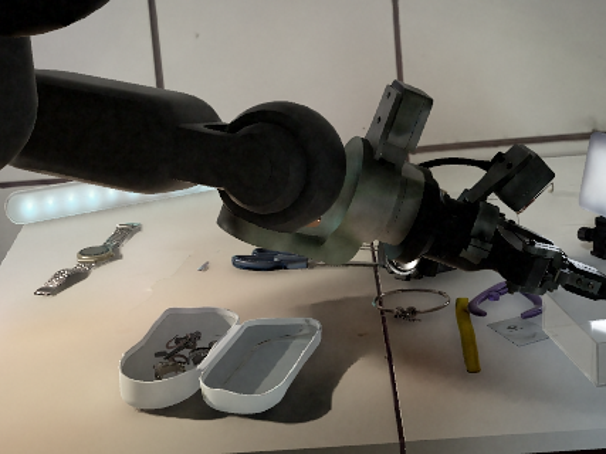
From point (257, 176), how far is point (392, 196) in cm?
10.3

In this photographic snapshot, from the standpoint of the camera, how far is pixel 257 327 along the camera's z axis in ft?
4.225

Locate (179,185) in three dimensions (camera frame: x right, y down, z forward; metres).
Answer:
(-0.091, -0.031, 1.171)

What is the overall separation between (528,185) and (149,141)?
11.05 inches

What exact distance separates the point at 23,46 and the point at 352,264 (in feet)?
2.121

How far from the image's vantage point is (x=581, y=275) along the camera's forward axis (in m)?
1.211

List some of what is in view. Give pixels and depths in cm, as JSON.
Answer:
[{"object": "silver watch", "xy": [100, 251], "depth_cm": 152.6}, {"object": "purple handled pliers", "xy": [501, 290], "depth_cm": 135.0}, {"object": "silver bangle", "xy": [399, 311], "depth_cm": 131.5}, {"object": "white glasses case", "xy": [254, 378], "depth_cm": 121.1}, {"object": "yellow flat stick", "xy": [461, 312], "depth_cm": 131.0}]

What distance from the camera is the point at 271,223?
1.135 metres

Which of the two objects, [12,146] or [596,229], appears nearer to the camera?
[12,146]

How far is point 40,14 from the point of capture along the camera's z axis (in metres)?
0.719

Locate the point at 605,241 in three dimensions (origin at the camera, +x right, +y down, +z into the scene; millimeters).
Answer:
(269, 13, 1410)

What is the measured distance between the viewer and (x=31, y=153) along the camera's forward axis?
46.34 inches

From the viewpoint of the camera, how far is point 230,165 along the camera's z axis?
1121 mm

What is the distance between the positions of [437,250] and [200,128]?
0.196m

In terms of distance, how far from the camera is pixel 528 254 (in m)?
1.163

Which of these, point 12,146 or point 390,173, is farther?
point 390,173

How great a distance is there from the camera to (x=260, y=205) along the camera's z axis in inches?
43.94

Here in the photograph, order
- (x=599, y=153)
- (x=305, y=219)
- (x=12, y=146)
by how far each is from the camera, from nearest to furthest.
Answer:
(x=12, y=146), (x=305, y=219), (x=599, y=153)
